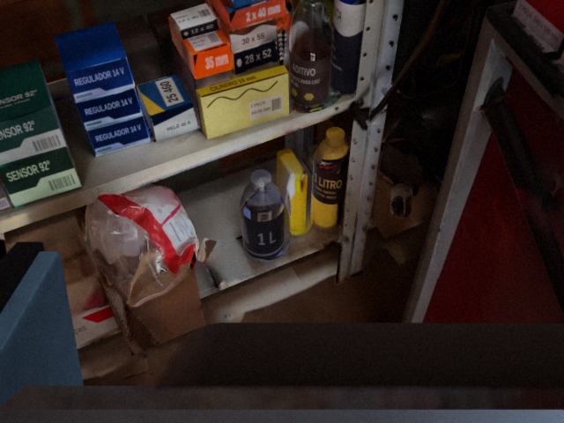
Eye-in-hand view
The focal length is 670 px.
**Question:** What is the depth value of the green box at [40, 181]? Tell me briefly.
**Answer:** It's about 95.5 cm away.

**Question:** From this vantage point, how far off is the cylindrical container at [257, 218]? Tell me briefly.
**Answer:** About 127.3 cm from the camera.

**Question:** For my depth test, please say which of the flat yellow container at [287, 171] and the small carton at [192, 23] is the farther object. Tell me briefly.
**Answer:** That would be the flat yellow container.

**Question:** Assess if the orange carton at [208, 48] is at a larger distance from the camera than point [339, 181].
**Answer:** no

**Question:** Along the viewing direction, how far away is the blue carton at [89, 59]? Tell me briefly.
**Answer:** The camera is 92.6 cm from the blue carton at [89, 59].

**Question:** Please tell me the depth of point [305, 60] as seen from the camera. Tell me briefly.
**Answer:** Roughly 102.2 cm from the viewpoint.

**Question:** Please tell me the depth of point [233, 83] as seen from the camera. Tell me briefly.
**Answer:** 100.6 cm.

